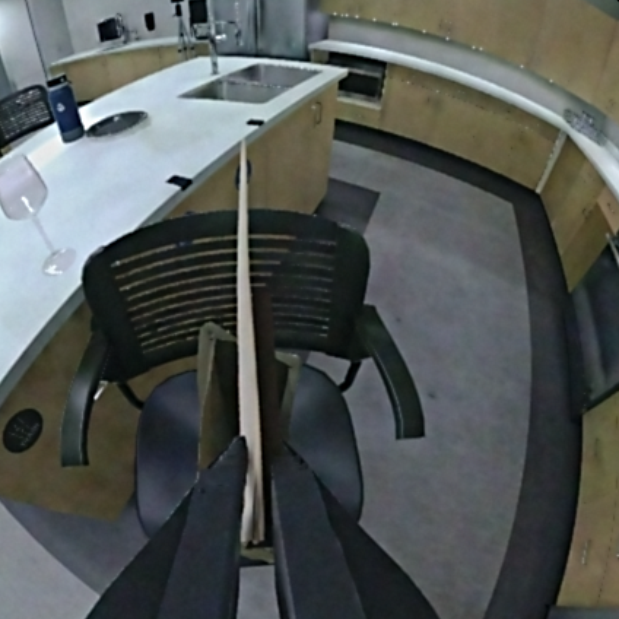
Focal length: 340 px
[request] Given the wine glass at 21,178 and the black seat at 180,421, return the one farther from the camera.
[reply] black seat
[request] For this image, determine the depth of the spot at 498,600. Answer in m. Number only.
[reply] 0.876
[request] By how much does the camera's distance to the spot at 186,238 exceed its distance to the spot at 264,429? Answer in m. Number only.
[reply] 0.383
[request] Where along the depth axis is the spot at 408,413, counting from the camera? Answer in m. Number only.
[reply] 0.487
